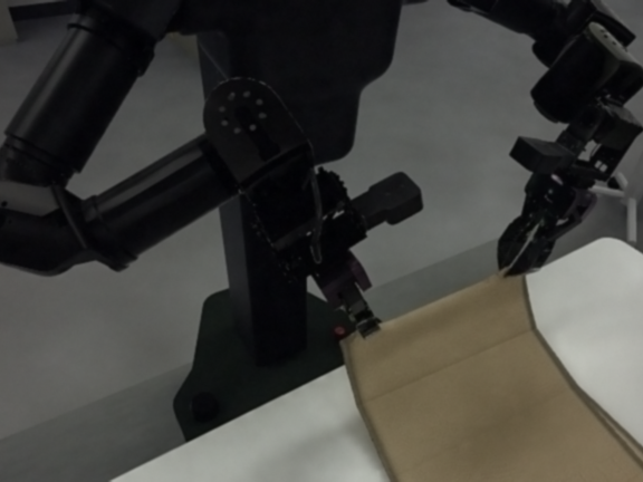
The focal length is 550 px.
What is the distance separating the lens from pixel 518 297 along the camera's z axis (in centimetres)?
87.7

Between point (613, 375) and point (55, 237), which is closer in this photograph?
point (55, 237)

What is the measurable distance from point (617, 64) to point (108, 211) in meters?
0.63

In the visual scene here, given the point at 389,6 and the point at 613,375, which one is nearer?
the point at 389,6

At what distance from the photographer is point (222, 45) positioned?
0.74 metres

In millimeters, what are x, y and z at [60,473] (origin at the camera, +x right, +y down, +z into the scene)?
(-721, 645, 1541)

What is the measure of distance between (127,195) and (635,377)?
79.6 cm

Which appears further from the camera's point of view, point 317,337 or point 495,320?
point 317,337

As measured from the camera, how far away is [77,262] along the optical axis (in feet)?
1.71

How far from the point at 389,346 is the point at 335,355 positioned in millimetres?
702

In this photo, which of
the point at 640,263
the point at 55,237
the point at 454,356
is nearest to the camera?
the point at 55,237

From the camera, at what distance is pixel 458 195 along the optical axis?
8.534 ft

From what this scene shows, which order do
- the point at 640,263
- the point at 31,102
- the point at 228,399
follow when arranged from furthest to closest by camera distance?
the point at 228,399 > the point at 640,263 > the point at 31,102

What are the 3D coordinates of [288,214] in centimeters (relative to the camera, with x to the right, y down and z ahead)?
(-3.3, -2.6, 55.2)

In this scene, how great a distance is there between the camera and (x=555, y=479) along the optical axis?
28.53 inches

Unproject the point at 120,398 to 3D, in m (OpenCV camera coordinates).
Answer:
(-0.625, 0.491, 1.725)

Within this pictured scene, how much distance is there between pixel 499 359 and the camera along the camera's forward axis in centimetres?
84.8

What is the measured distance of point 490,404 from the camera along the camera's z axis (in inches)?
31.59

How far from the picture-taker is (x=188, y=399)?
1364mm

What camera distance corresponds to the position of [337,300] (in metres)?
0.63

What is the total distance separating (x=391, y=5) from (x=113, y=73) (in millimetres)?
376

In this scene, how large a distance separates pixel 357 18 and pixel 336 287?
36.8 cm

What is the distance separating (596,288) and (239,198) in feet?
2.31
